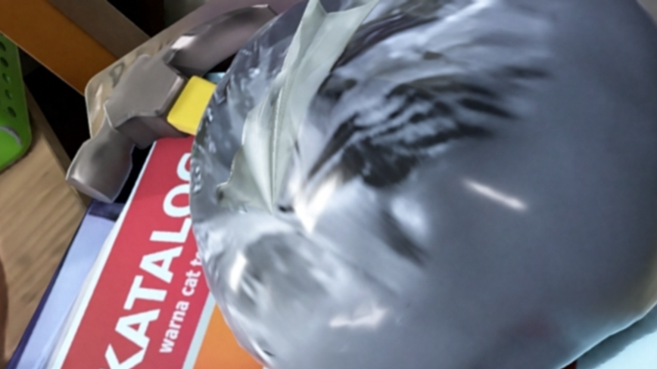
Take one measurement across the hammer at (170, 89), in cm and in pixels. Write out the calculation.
True size ≈ 10.8 cm
Edges: (89, 195), (232, 10)
Size in the image = √((232 - 89)² + (195 - 10)²) = 234 px
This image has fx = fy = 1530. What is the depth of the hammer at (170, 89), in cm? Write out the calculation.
Depth = focal length × true size / size in the image = 1530 × 10.8 / 234 = 70.6 cm
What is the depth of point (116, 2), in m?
1.333
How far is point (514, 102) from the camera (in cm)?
47.9
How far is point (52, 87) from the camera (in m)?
1.333
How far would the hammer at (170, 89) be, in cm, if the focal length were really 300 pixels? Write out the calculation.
Depth = focal length × true size / size in the image = 300 × 10.8 / 234 = 13.8 cm
